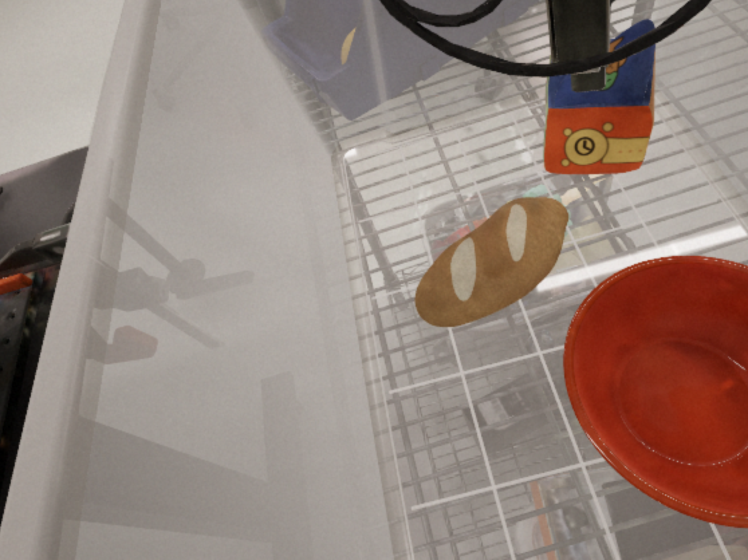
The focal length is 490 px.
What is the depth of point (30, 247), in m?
0.41
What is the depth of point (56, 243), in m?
0.41
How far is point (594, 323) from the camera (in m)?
0.33
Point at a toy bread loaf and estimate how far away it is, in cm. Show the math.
Position in the image: (523, 240)
Endpoints: (422, 320), (567, 210)
Apparent size = sqrt((567 - 422)^2 + (320 - 210)^2) = 182 px
Actual size: about 13.9 cm
Depth = focal length * actual size / apparent size = 490 * 13.9 / 182 = 37.4 cm
